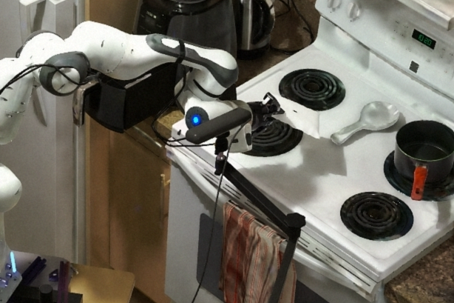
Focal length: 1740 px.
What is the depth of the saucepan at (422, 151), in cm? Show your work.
Physical span ≈ 18.6 cm
Opposite edges: (400, 173), (448, 127)
Apparent span = √((448 − 400)² + (173 − 127)²) = 66 px
Distance from the camera = focal length × physical span / apparent span = 1740 × 18.6 / 66 = 490.4 cm
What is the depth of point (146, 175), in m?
5.013
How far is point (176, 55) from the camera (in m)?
4.157
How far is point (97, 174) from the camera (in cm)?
512.4
